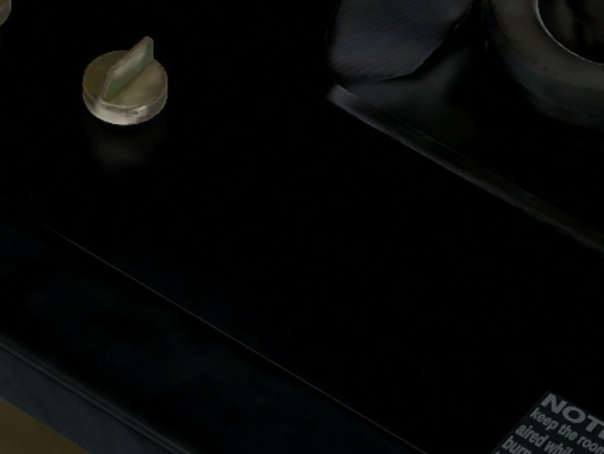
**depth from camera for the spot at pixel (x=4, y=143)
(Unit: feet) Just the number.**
5.9

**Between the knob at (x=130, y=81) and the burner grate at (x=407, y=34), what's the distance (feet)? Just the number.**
0.4

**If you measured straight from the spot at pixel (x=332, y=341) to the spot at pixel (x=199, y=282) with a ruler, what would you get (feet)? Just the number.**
0.2

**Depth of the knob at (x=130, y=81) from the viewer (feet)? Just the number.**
5.9

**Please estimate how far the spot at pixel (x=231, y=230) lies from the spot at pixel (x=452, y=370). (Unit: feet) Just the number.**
0.4

